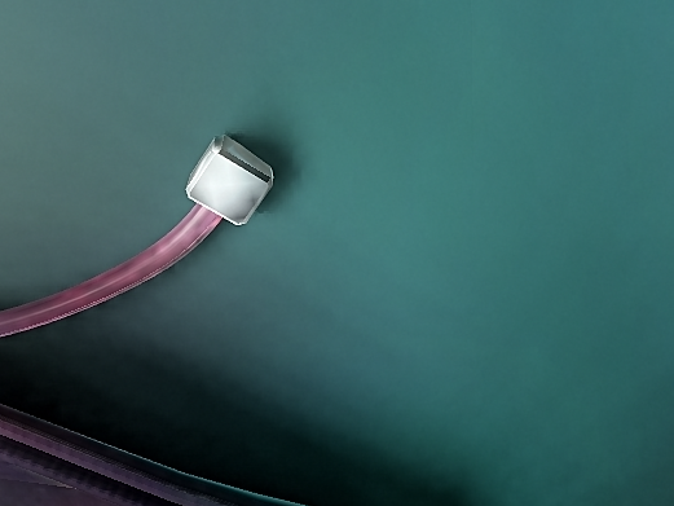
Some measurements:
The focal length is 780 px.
<question>Find the depth of pixel (421, 22). (in centimeters)</question>
<answer>7.8 cm</answer>
<question>What's the depth of pixel (16, 285) in this frame (centimeters)?</question>
<answer>9.7 cm</answer>
<question>how far away is pixel (71, 469) from the camera in this shot
(in centimeters)</question>
<answer>8.9 cm</answer>
